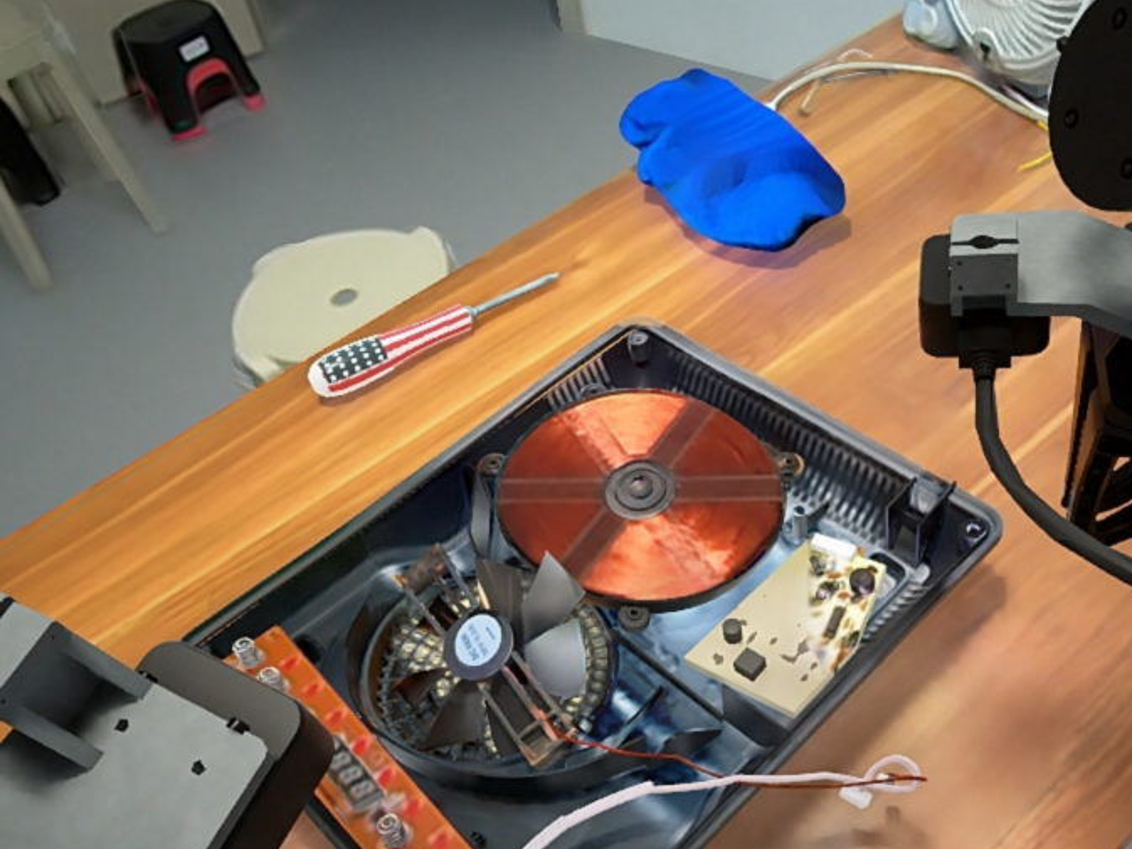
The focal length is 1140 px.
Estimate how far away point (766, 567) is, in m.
0.622
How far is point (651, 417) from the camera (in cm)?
65.6
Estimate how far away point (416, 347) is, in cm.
79.5
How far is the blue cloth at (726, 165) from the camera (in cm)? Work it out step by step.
True size ~ 10.9 cm
Edges: (679, 218), (776, 112)
Apparent size = sqrt((776 - 679)**2 + (218 - 112)**2) = 144 px
Depth = focal length * true size / apparent size = 1140 * 10.9 / 144 = 86.3 cm
